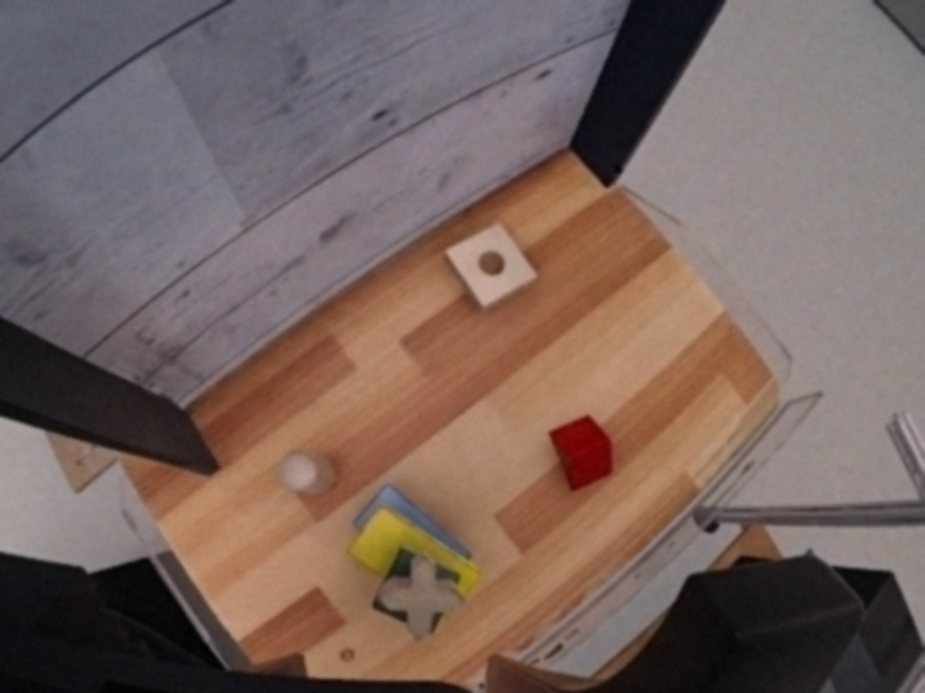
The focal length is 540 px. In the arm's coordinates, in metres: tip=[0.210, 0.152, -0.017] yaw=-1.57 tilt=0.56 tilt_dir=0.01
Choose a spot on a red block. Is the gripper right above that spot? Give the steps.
Red block: at (581, 446)
Where the gripper would land: (399, 616)
Offset right in the picture ≈ 0.104 m
Offset up in the picture ≈ 0.079 m
Picture right, in the arm's axes = (cos(yaw), sin(yaw)) = (cos(-1.57), sin(-1.57)) = (0.001, -1.000)
Picture up, in the arm's axes = (-sin(yaw), cos(yaw)) = (1.000, 0.001)
Move = offset right · picture right + offset up · picture up = 0.104 · (0.001, -1.000) + 0.079 · (1.000, 0.001) = (0.079, -0.104) m
Target = tip + move = (0.210, 0.152) + (0.079, -0.104) = (0.289, 0.048) m
Distance to move = √(0.079² + (-0.104)²) = 0.131 m
Lined up (within 0.02 m)? 0.131 ≥ 0.02, so no
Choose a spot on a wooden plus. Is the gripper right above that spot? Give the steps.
Wooden plus: at (408, 595)
Where the gripper would land: (399, 616)
Offset right in the picture ≈ 0.003 m
Offset up in the picture ≈ 0.014 m
Picture right, in the arm's axes = (cos(yaw), sin(yaw)) = (cos(-1.57), sin(-1.57)) = (0.001, -1.000)
Picture up, in the arm's axes = (-sin(yaw), cos(yaw)) = (1.000, 0.001)
Move = offset right · picture right + offset up · picture up = 0.003 · (0.001, -1.000) + 0.014 · (1.000, 0.001) = (0.014, -0.003) m
Target = tip + move = (0.210, 0.152) + (0.014, -0.003) = (0.224, 0.149) m
Distance to move = √(0.014² + (-0.003)²) = 0.014 m
Lined up (within 0.02 m)? 0.014 < 0.02, so yes
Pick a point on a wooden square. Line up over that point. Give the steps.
Wooden square: at (480, 293)
Where the gripper would land: (399, 616)
Offset right in the picture ≈ 0.047 m
Offset up in the picture ≈ 0.174 m
Picture right, in the arm's axes = (cos(yaw), sin(yaw)) = (cos(-1.57), sin(-1.57)) = (0.001, -1.000)
Picture up, in the arm's axes = (-sin(yaw), cos(yaw)) = (1.000, 0.001)
Move = offset right · picture right + offset up · picture up = 0.047 · (0.001, -1.000) + 0.174 · (1.000, 0.001) = (0.174, -0.047) m
Target = tip + move = (0.210, 0.152) + (0.174, -0.047) = (0.384, 0.105) m
Distance to move = √(0.174² + (-0.047)²) = 0.180 m
Lined up already (within 0.02 m)? 0.180 ≥ 0.02, so no
